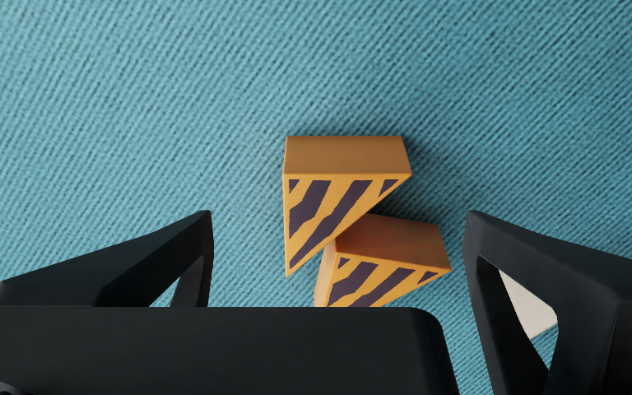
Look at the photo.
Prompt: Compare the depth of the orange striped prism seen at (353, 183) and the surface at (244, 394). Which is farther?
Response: The orange striped prism seen at (353, 183)

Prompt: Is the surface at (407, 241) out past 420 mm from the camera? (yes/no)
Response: No

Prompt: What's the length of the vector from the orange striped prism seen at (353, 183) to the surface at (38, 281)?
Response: 110 mm

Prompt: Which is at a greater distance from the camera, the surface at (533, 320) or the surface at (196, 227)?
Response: The surface at (533, 320)

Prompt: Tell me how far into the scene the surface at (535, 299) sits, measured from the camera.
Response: 233 mm

